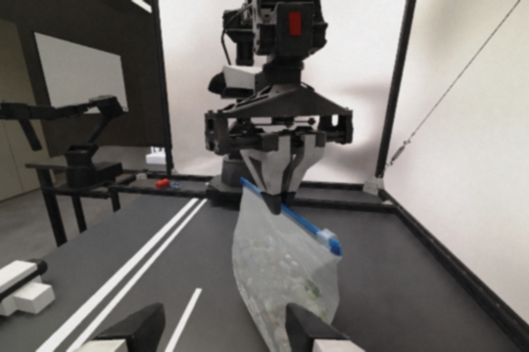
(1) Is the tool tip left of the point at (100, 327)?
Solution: no
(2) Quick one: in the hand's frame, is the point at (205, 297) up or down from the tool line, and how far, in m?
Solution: The up/down offset of the point at (205, 297) from the tool axis, in gripper coordinates, is 0.186 m down.
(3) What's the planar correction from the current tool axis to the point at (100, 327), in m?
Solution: To line the gripper up with the point at (100, 327) in its own frame, it should move 0.179 m left and 0.189 m down.
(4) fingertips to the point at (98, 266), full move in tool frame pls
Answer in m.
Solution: Measured from the fingertips in the tool frame, the point at (98, 266) lies 0.253 m left, 0.185 m down and 0.285 m forward.
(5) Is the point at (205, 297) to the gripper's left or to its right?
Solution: Confirmed: left.
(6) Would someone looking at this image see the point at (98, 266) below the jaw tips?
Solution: No.
